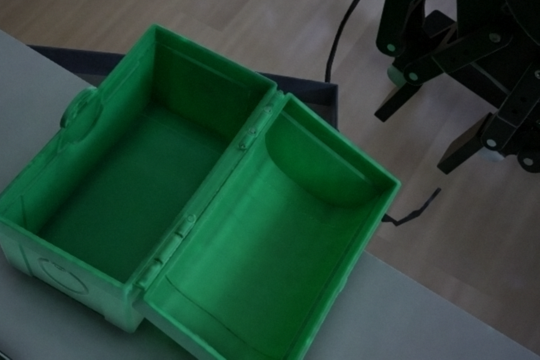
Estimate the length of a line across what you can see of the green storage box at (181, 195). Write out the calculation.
Physical size ≈ 15.7 cm
Edge pixels: (59, 125), (342, 288)
Size in pixels = √((342 - 59)² + (288 - 125)²) = 327 px
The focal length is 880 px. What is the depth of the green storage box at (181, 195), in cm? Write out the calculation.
Distance from the camera = focal length × physical size / size in pixels = 880 × 15.7 / 327 = 42.3 cm
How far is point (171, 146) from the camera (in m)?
0.492
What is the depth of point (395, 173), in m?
1.231
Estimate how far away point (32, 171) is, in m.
0.416
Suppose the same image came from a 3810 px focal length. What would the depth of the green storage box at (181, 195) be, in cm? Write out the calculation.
Distance from the camera = focal length × physical size / size in pixels = 3810 × 15.7 / 327 = 182.9 cm
